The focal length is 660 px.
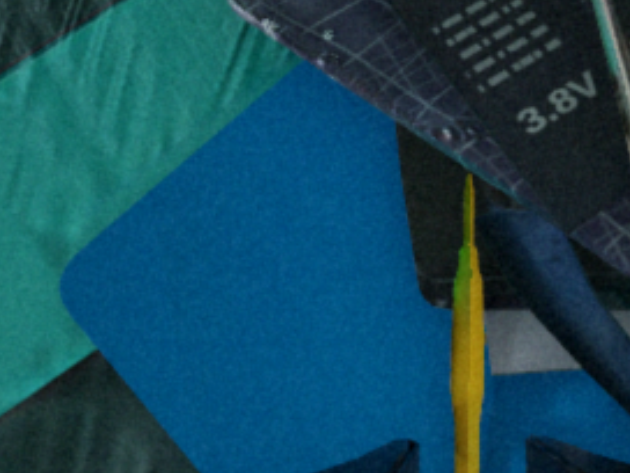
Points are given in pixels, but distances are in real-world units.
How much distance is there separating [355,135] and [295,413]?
8.6 cm

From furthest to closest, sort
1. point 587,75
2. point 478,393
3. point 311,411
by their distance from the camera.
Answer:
point 311,411
point 478,393
point 587,75

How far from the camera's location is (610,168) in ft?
0.476

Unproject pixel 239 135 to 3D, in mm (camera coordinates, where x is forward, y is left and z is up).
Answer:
(218, 23, 33)

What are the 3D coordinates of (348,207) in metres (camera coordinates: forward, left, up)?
(0.209, -0.011, 0.009)

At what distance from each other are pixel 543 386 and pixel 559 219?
0.069m

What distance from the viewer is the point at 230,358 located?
21.2 centimetres

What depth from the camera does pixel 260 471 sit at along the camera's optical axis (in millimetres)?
206

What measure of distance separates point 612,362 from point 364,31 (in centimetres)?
11.3

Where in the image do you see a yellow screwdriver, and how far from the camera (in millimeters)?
(466, 455), 179 millimeters

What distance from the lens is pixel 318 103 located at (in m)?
0.214

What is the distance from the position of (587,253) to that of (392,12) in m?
0.088

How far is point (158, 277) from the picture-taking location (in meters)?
0.218

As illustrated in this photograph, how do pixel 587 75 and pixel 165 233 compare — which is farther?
pixel 165 233

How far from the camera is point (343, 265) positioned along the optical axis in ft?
0.681

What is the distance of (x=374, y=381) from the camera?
0.665 ft

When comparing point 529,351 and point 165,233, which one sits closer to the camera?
point 529,351

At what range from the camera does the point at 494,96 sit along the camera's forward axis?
160mm
